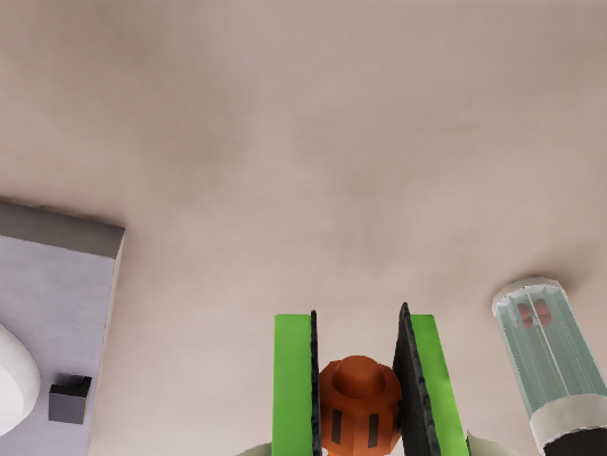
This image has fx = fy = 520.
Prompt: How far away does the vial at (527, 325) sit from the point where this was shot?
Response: In camera coordinates, the vial at (527, 325) has a depth of 17.9 cm.

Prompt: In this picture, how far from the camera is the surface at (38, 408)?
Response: The depth of the surface at (38, 408) is 22.5 cm.

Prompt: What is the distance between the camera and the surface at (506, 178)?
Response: The surface at (506, 178) sits 15.7 cm from the camera.

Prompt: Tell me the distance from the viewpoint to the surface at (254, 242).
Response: The surface at (254, 242) appears at a camera distance of 17.6 cm.

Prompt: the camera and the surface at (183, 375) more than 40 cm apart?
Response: no

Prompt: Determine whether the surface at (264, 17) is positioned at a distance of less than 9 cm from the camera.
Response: no

